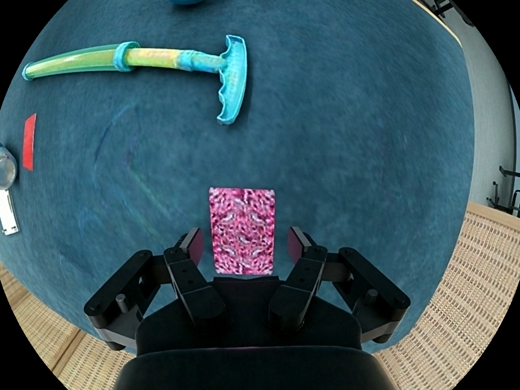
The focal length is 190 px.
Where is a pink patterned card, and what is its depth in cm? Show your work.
Location: (229, 209)
Endpoints: (211, 230), (273, 232)
Apparent size = √((273 − 211)² + (232 − 230)²) = 62 px
Real size ≈ 5.7 cm
Depth = focal length × real size ÷ apparent size = 190 × 5.7 ÷ 62 = 17.5 cm
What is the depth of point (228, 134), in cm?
15.2
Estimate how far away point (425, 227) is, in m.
0.192
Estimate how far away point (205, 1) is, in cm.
11.8
